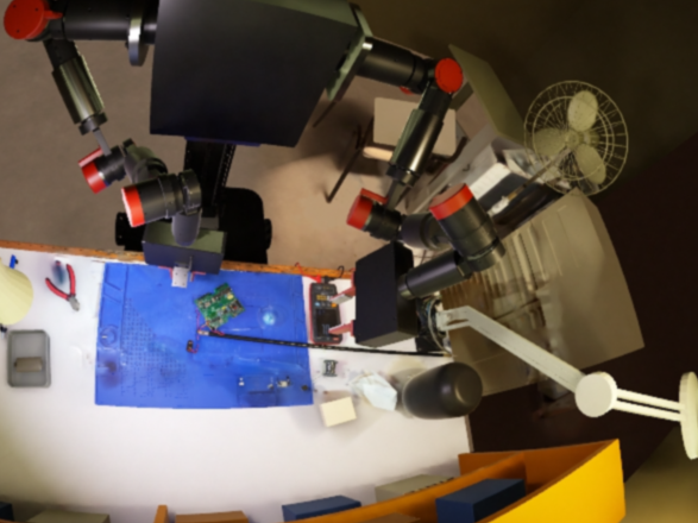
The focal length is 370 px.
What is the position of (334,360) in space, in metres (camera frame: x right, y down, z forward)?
(-0.030, 0.210, 0.760)

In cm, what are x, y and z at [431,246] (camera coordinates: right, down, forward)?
(12.0, -2.2, 52.8)

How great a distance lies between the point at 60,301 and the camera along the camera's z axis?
1.901ft

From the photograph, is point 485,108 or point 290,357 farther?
point 485,108

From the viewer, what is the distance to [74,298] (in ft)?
1.93

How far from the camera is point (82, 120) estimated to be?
502 mm

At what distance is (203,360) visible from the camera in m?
0.67

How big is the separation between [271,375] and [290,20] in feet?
2.11

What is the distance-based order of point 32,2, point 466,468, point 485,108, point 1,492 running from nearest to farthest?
point 32,2 → point 1,492 → point 466,468 → point 485,108

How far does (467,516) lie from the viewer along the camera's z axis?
45.2 centimetres

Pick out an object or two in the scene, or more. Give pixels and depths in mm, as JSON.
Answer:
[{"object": "green circuit board", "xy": [222, 312], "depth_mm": 726}, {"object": "cream rectangular block", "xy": [333, 416], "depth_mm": 721}, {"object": "white tissue paper", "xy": [372, 383], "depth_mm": 787}, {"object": "blue silicone work mat", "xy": [143, 336], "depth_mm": 634}]

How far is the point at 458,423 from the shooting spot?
858mm

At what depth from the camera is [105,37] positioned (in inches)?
16.24

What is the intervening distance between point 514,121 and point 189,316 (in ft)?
5.98

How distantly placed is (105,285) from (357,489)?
680 mm

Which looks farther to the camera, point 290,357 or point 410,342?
point 410,342

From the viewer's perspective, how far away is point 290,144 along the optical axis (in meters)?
0.71

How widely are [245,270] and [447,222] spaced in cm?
51.6
